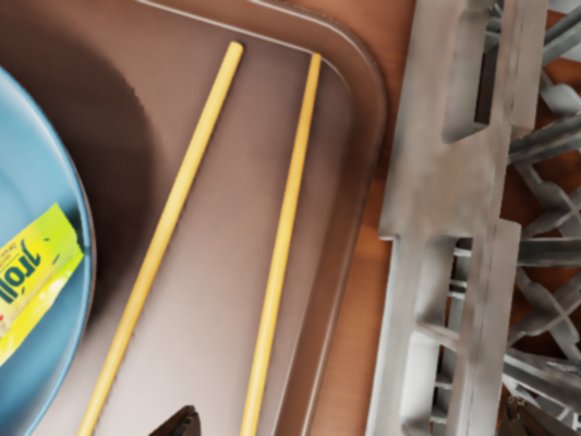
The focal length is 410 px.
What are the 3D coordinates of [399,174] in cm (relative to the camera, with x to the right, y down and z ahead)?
(5.5, -2.2, 20.5)

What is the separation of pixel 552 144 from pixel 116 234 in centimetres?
20.9

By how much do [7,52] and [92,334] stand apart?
145mm

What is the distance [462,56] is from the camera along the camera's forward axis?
168 mm

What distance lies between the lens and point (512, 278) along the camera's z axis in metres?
0.120

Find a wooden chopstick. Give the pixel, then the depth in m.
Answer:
[285, 222], 0.206 m

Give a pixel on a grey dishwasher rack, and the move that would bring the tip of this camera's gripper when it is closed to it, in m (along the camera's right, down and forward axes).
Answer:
[447, 147], offset (0.049, -0.073, 0.072)

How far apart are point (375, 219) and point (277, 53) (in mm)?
103

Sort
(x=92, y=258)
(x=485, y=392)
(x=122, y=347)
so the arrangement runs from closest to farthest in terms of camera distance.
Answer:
(x=485, y=392) → (x=92, y=258) → (x=122, y=347)

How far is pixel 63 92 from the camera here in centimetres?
20.9

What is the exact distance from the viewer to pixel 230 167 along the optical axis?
8.40 inches

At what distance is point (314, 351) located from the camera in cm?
19.9

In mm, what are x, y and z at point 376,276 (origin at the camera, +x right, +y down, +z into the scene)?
(46, 31, 221)

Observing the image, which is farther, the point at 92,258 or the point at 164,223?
the point at 164,223

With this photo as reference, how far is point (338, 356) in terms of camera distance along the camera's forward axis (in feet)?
0.708

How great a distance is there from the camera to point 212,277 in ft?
0.684

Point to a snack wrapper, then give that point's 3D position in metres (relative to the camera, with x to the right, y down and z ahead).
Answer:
(51,246), at (-0.094, 0.011, 0.165)

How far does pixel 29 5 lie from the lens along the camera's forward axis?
0.211 m

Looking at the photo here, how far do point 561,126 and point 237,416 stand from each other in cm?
20.3

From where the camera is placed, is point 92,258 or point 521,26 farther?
point 92,258
